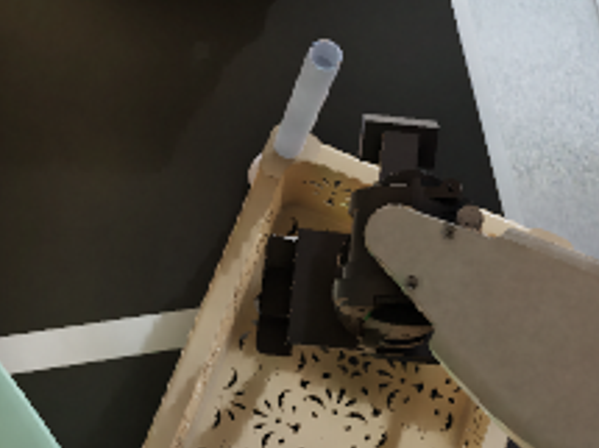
(1) How far away does the beige basket at [330, 443] sit from the point where this was shot in centimetres? Number only.
Solution: 111.5
(2) How far away does pixel [380, 262] sit from the point where this was shot in centimetres? Number only.
Solution: 86.8
(3) How far away does pixel [310, 413] sit from the point where this was shot in centimetres? Number only.
Solution: 112.0
(4) How far away does the white pole at [324, 51] sit from the point where this was shot in centimetres? Number only.
Solution: 100.8
(5) How far away does pixel [338, 371] sit from the point where this was shot in centimetres? Number only.
Solution: 113.1
